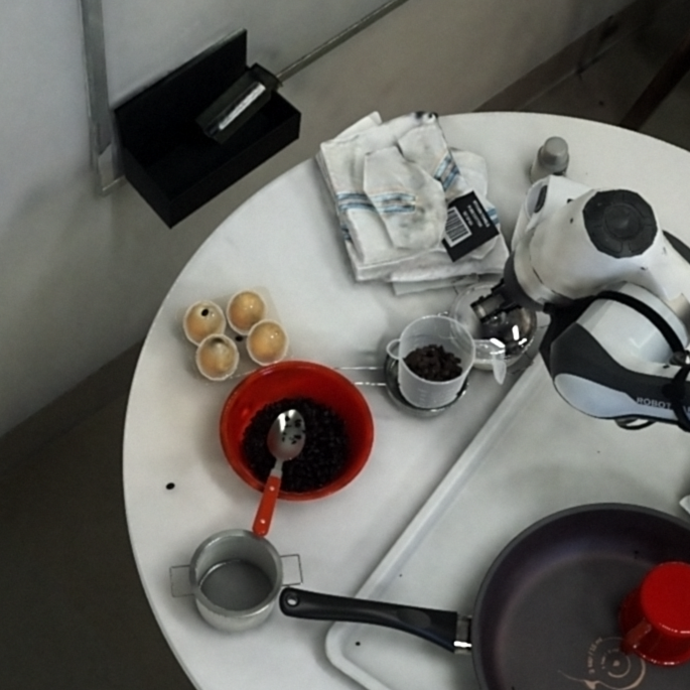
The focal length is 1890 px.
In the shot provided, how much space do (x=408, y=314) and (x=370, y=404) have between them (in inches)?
4.86

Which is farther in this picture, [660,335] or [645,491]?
[645,491]

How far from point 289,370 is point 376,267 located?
0.185 meters

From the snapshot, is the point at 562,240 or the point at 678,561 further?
the point at 678,561

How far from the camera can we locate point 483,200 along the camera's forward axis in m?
2.182

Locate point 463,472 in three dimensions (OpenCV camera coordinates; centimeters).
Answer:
(12.8, 13.7, 202.7)

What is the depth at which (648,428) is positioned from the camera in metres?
2.091

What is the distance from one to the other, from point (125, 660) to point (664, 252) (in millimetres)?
1234

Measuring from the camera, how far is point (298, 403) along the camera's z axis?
206.4 cm

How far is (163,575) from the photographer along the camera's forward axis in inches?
77.77

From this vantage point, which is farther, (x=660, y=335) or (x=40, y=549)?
(x=40, y=549)

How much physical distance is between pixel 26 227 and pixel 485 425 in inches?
26.42

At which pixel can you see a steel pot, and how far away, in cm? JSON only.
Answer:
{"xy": [218, 580], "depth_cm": 197.6}

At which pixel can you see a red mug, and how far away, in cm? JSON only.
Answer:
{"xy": [682, 606], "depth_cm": 190.5}

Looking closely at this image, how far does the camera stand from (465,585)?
1.988m

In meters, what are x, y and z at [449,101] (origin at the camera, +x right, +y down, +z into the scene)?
(0.166, -0.387, 2.990)

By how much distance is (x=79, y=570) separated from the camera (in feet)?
9.026

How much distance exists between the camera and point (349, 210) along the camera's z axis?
216.4 centimetres

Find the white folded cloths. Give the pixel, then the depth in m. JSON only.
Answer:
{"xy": [427, 168], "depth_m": 2.167}

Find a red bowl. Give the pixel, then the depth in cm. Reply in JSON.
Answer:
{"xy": [361, 419], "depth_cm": 202.6}

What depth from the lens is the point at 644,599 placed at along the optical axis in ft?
6.252
